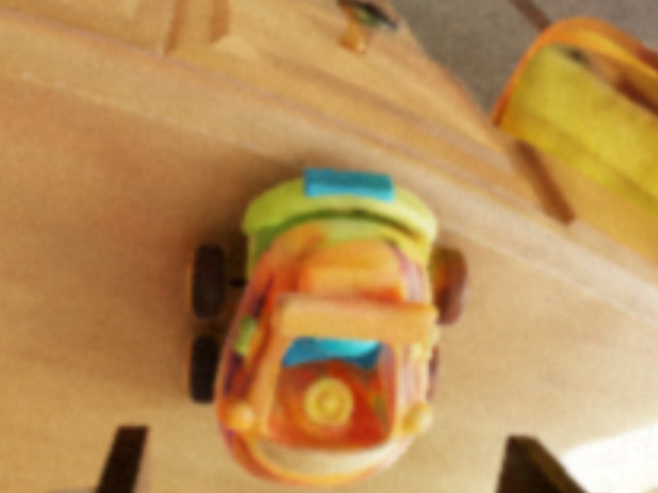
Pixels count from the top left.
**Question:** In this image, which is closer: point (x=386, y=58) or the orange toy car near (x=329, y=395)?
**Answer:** orange toy car near (x=329, y=395)

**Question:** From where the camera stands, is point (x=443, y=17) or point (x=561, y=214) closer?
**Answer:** point (x=561, y=214)

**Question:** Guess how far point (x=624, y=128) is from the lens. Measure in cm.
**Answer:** 49.6

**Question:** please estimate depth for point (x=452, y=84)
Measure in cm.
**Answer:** 36.8

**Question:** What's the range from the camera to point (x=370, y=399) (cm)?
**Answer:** 24.4

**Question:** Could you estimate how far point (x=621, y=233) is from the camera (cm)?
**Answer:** 34.9

